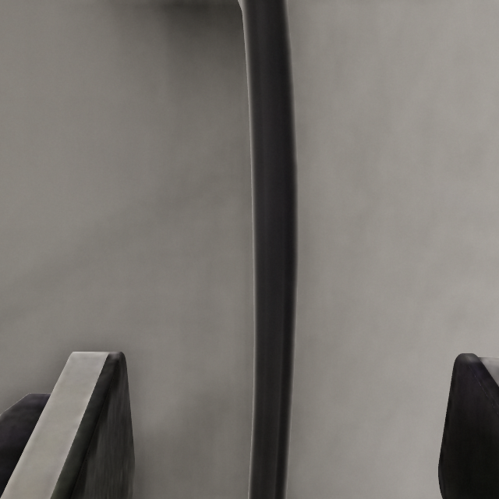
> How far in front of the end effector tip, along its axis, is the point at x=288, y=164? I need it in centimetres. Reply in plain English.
Ignoring sideways offset, the point at x=288, y=164 is ahead of the fingertips along the gripper's pointing direction by 1.1 centimetres.
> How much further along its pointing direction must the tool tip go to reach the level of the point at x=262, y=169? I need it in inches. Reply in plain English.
Measured along the approach axis, the fingertips are short of the point at x=262, y=169 by 0.4 inches.
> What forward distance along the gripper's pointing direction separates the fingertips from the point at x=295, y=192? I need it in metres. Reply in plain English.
In the gripper's forward direction, the gap from the tips to the point at x=295, y=192 measures 0.012 metres.
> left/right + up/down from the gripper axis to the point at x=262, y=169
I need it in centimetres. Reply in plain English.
The in-plane displacement from the gripper axis to the point at x=262, y=169 amounts to 0.3 centimetres left and 3.1 centimetres up.
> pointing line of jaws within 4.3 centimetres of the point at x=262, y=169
Yes
